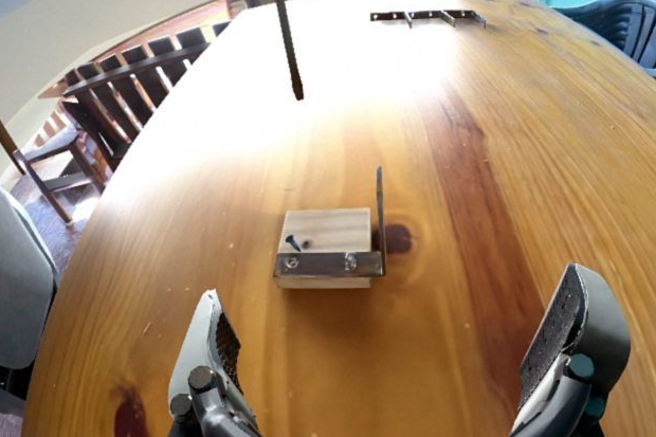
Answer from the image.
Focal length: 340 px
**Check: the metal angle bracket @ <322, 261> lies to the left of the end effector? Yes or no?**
yes

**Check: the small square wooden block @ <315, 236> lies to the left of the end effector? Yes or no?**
yes

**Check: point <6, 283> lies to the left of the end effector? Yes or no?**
yes

